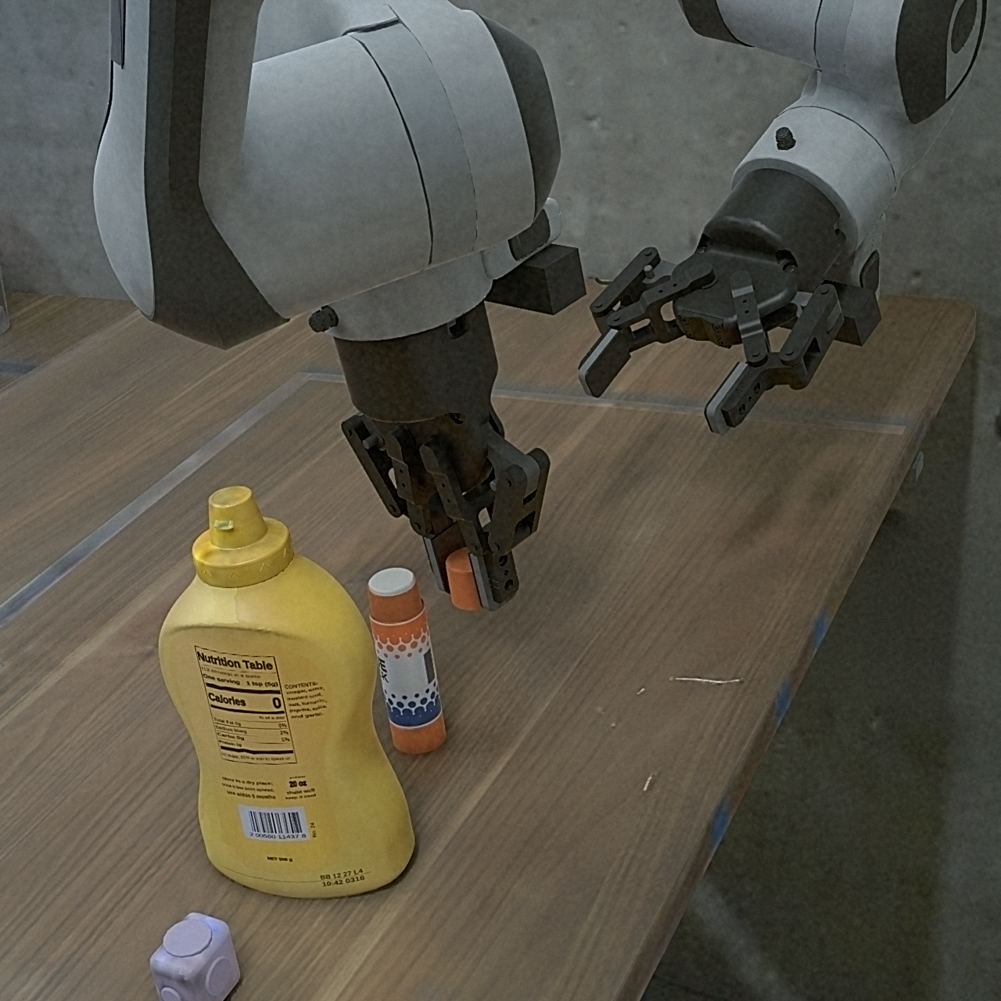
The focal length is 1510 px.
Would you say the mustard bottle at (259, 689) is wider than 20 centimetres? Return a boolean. False
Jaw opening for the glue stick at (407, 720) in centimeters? 2.7 centimetres.
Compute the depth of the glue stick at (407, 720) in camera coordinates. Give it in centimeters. 75.4 centimetres.
